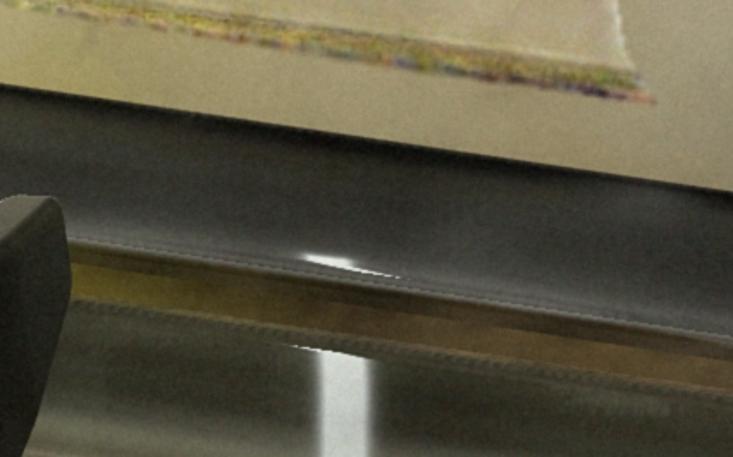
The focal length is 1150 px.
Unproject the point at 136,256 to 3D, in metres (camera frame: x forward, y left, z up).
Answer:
(0.180, 0.035, -0.004)

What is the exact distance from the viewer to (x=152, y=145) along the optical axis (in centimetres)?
17.8

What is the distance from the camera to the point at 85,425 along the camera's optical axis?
16.8 cm

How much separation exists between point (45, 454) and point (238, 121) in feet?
0.18

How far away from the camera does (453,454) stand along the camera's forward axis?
16.4 centimetres

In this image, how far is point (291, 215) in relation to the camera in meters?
0.17

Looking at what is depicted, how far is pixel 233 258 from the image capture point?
0.17 meters

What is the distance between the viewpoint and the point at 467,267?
171 mm

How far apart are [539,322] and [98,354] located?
0.218ft

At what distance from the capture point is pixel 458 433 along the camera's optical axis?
164 mm

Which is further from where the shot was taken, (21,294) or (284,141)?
(284,141)

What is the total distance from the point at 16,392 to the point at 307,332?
0.08 metres

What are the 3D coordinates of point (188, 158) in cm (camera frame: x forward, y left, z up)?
(17.7, 2.7, 1.1)

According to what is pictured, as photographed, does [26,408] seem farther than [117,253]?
No

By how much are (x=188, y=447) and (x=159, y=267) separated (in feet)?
0.11

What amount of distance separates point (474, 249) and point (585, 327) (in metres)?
0.02

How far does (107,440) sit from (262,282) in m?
0.03

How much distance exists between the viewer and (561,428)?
6.44 inches

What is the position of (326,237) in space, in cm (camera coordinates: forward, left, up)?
(17.3, 0.6, -0.1)

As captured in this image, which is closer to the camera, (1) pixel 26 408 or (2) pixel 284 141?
(1) pixel 26 408

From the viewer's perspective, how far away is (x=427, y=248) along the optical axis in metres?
0.17
